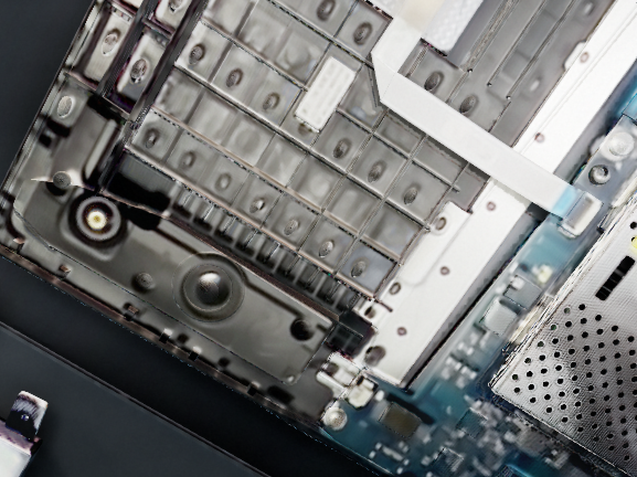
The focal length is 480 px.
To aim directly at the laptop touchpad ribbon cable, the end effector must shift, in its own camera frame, up.
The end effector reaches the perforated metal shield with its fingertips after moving 6.9 centimetres right, 2.7 centimetres up and 3.7 centimetres forward.
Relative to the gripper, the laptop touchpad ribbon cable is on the right.
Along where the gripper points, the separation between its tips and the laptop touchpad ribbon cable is 4.3 centimetres.
